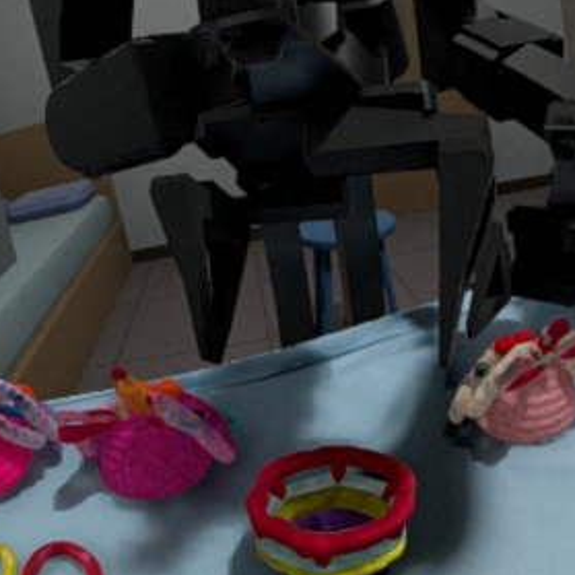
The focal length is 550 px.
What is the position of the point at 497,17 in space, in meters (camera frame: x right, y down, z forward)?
(0.257, -0.306, 0.559)

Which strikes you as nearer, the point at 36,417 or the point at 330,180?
the point at 330,180

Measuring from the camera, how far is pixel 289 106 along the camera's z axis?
0.209 meters

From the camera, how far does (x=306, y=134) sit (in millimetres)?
203

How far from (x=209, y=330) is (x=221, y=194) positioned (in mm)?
64

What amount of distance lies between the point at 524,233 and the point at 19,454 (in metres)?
0.373

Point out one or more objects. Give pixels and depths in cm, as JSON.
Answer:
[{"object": "pink lion head ornament", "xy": [174, 448], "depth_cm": 29.3}]

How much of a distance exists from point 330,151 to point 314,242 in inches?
55.64

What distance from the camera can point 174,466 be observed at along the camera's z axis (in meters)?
0.291

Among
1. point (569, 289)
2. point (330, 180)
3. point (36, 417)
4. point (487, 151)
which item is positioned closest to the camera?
point (487, 151)

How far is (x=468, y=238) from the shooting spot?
18.3 cm

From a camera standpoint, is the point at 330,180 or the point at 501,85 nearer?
the point at 330,180

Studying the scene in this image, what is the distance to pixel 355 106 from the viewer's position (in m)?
0.199

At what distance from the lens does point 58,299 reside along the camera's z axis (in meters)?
1.967

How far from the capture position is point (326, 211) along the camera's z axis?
0.254 meters

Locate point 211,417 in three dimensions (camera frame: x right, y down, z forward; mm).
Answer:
(-44, 78, 321)

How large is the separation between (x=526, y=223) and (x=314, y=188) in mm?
200

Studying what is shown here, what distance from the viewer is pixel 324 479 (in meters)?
0.257
